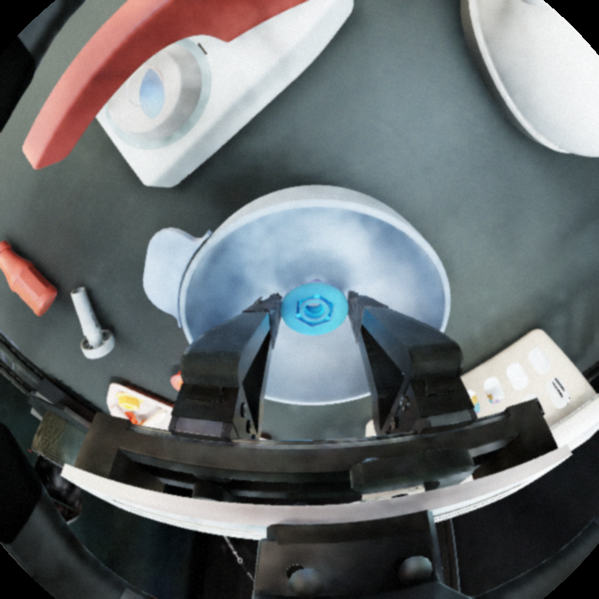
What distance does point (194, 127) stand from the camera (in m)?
0.082

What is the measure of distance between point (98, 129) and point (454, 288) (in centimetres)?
24.3

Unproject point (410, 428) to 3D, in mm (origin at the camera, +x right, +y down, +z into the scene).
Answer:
(34, 40, 70)

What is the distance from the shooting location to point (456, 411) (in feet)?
0.207

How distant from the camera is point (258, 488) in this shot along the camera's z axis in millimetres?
71

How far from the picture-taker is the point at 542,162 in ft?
0.323

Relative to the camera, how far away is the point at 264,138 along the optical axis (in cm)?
10.9

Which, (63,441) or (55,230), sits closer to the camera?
(55,230)

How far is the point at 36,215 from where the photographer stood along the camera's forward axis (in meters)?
0.123

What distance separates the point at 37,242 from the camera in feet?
0.451

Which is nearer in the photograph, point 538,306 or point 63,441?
point 538,306

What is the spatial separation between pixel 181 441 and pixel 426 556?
6.4cm

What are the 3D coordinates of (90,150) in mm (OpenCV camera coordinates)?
(-121, -86, 103)

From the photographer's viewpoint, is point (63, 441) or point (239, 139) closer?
point (239, 139)

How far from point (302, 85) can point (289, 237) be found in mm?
78

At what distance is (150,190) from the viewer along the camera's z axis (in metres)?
0.123
